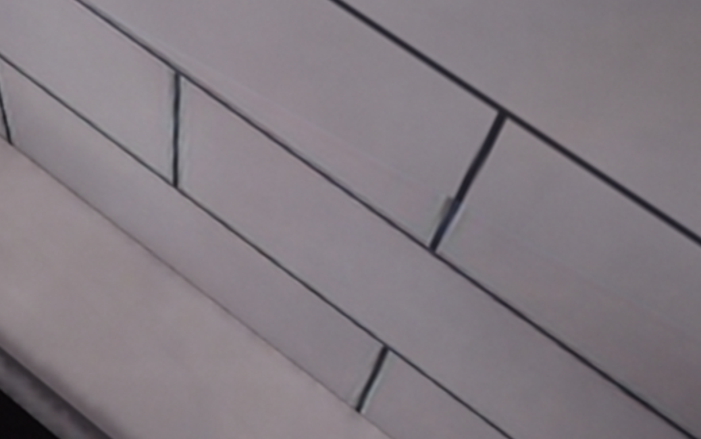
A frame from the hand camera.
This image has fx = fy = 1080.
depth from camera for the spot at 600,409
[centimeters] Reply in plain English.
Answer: Seen from the camera, the spot at 600,409 lies at a depth of 16.2 centimeters.
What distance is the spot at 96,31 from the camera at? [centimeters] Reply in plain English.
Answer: The range from the camera to the spot at 96,31 is 17.6 centimeters.
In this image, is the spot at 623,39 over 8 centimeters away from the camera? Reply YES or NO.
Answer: YES
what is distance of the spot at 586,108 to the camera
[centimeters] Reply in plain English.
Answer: Along the camera's viewing axis, the spot at 586,108 is 11.8 centimeters out.
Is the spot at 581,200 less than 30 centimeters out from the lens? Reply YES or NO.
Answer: YES
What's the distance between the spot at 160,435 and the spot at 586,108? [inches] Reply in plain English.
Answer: The 3D distance between the spot at 160,435 and the spot at 586,108 comes to 5.1 inches.
